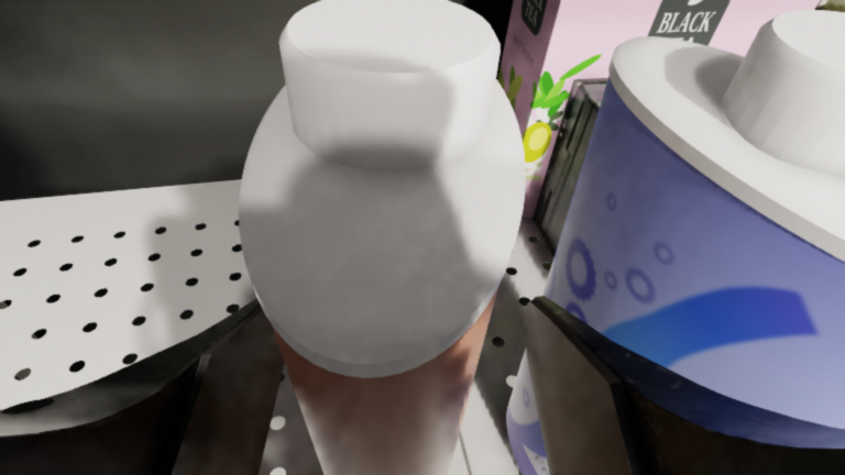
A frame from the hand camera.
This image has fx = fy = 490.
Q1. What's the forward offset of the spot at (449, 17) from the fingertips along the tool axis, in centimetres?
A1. 0.9 centimeters

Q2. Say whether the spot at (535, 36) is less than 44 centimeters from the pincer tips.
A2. yes

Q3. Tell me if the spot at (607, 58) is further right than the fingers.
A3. yes

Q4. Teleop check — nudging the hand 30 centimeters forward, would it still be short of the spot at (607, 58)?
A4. no

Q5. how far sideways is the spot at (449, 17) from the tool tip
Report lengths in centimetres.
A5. 0.9 centimeters right

